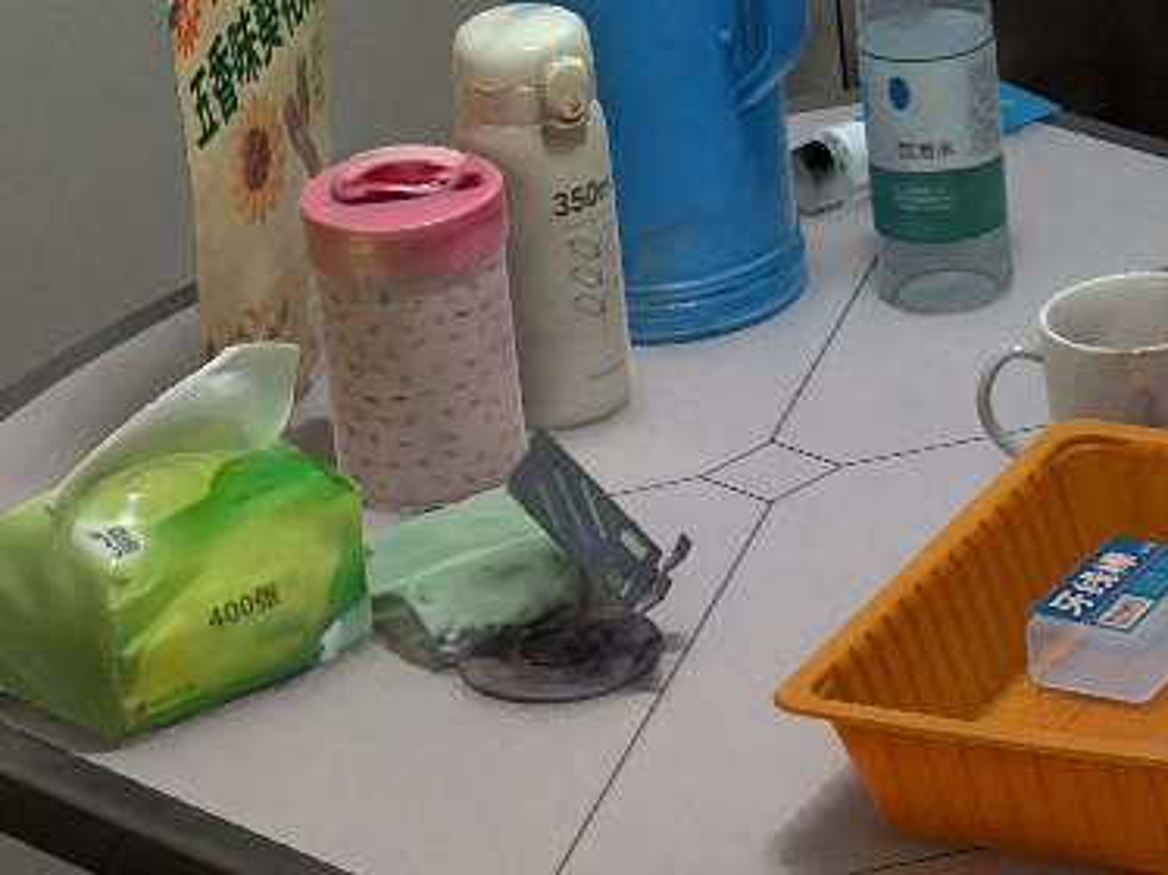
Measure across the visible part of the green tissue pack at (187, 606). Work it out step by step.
Physical size ≈ 11.6 cm
Opposite edges: (113, 435), (229, 702)
Size in the image = √((229 - 113)² + (702 - 435)²) = 291 px
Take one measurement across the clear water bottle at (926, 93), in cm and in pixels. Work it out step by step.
Physical size ≈ 6.0 cm
Opposite edges: (861, 99), (998, 87)
Size in the image = √((998 - 861)² + (99 - 87)²) = 138 px
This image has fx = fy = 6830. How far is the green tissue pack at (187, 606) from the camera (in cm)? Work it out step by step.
Depth = focal length · physical size / size in the image = 6830 · 11.6 / 291 = 272.3 cm
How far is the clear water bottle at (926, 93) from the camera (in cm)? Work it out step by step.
Depth = focal length · physical size / size in the image = 6830 · 6.0 / 138 = 297.0 cm
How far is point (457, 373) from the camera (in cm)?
284.3
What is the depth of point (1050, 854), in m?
2.541
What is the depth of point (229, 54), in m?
2.877
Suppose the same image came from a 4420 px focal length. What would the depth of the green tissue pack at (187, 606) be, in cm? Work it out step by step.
Depth = focal length · physical size / size in the image = 4420 · 11.6 / 291 = 176.2 cm
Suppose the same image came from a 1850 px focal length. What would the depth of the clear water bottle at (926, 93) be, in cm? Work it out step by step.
Depth = focal length · physical size / size in the image = 1850 · 6.0 / 138 = 80.4 cm
